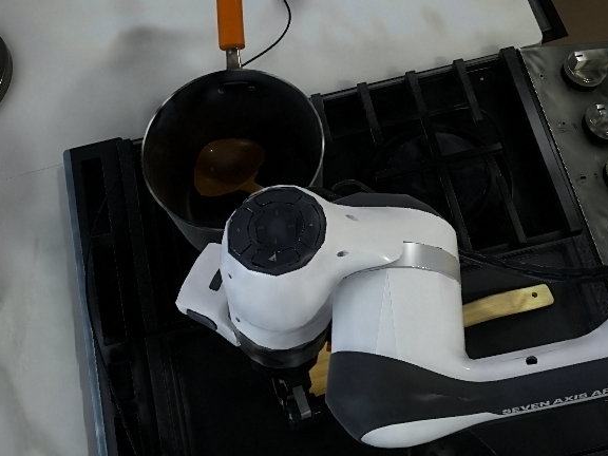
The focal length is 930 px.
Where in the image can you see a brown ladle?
(240, 171)

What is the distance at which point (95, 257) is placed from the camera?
1.085 metres

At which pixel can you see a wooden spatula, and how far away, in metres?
(501, 301), 0.974 metres

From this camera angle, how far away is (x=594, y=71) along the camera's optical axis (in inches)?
43.82

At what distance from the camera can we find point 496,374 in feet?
2.045

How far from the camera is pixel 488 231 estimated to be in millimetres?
1089

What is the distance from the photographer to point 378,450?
3.094ft

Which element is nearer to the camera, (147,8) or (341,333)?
(341,333)

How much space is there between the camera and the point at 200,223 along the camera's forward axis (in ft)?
3.471

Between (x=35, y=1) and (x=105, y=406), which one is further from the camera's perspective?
(x=35, y=1)

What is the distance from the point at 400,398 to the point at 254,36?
0.708 m

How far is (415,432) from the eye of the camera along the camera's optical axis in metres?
0.630

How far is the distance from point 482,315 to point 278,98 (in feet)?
1.044

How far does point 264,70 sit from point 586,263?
46.6 cm

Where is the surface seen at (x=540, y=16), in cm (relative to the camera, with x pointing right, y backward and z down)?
(57.5, -226.1, -51.4)

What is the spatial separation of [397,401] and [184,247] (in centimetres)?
55.3

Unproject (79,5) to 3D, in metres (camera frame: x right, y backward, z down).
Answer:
(-0.304, -1.262, -0.301)

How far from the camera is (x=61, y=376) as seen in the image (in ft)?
3.423

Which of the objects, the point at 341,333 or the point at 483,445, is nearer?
the point at 341,333

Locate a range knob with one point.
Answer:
[582, 62]
